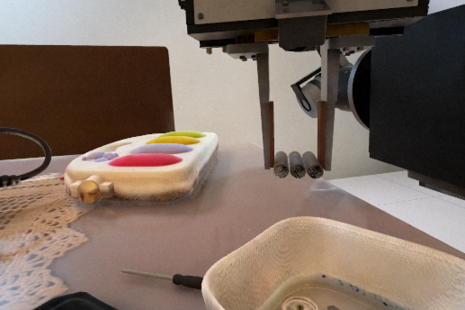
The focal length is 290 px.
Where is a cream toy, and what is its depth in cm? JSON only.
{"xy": [171, 179], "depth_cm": 29.0}
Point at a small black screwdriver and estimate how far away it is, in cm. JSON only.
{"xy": [195, 284], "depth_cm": 16.4}
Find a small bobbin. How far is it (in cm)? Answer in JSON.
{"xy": [297, 307], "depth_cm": 13.4}
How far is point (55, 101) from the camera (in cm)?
69.1
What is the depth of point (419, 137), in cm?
47.7
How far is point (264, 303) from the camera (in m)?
0.132
